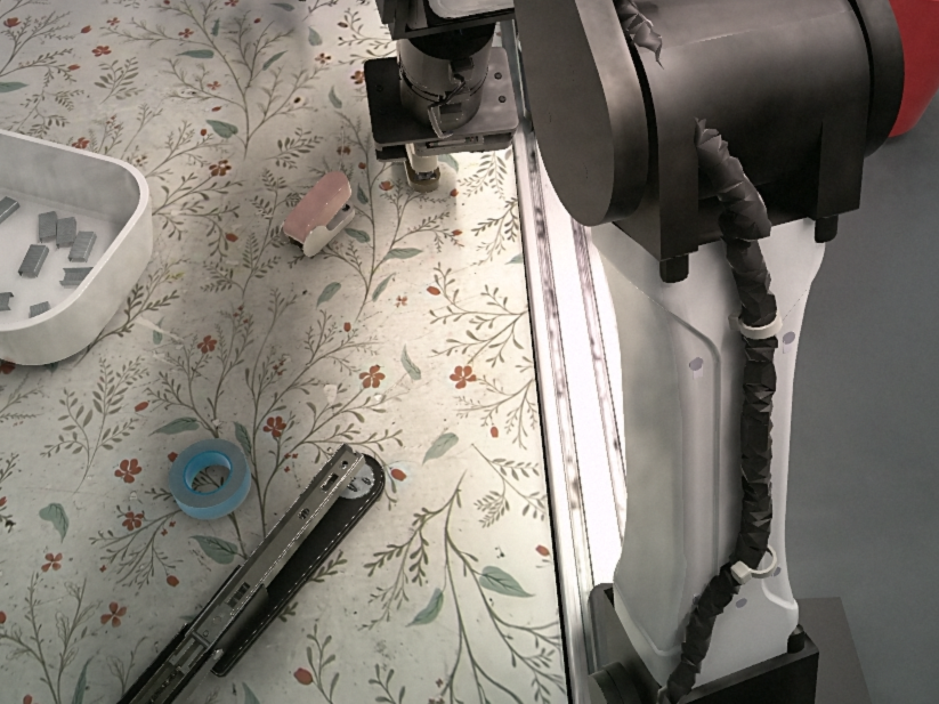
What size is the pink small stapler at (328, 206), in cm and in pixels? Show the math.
Real span: about 6.4 cm
Opposite edges: (294, 245), (349, 184)
Span in the image = sqrt((349 - 294)^2 + (245 - 184)^2) = 82 px
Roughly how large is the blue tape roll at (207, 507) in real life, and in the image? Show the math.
Real span: about 5.1 cm
Opposite edges: (192, 444), (228, 514)
Span in the image = sqrt((228 - 192)^2 + (514 - 444)^2) = 79 px
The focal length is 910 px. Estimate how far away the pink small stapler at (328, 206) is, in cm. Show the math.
Distance from the camera = focal length * real span / span in the image = 910 * 6.4 / 82 = 71.0 cm
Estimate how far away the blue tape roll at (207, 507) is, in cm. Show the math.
Distance from the camera = focal length * real span / span in the image = 910 * 5.1 / 79 = 58.7 cm
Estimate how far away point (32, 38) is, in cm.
87.6
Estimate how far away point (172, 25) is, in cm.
89.4
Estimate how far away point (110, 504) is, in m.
0.579
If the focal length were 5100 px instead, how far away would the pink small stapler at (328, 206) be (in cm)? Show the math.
Distance from the camera = focal length * real span / span in the image = 5100 * 6.4 / 82 = 398.0 cm
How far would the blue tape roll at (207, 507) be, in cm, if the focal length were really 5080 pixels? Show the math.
Distance from the camera = focal length * real span / span in the image = 5080 * 5.1 / 79 = 327.9 cm
